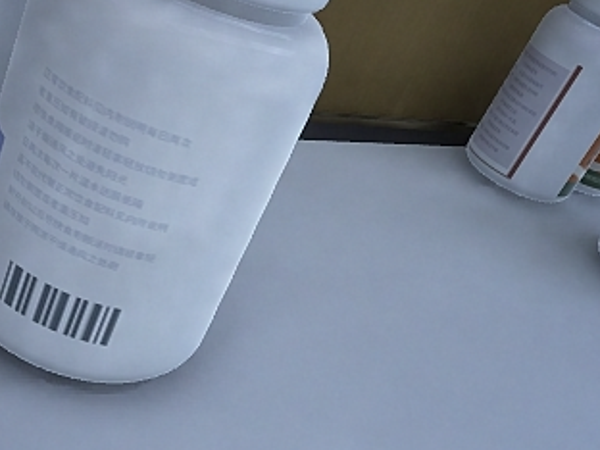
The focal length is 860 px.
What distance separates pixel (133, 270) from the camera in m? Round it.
0.14
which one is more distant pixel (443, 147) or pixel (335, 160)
pixel (443, 147)
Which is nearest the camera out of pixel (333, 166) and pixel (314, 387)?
pixel (314, 387)
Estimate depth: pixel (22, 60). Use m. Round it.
0.13
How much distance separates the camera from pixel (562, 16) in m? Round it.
0.31
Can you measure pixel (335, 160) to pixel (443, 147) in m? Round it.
0.08
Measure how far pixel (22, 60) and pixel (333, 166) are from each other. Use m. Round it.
0.16
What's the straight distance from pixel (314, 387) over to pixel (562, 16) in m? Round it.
0.19
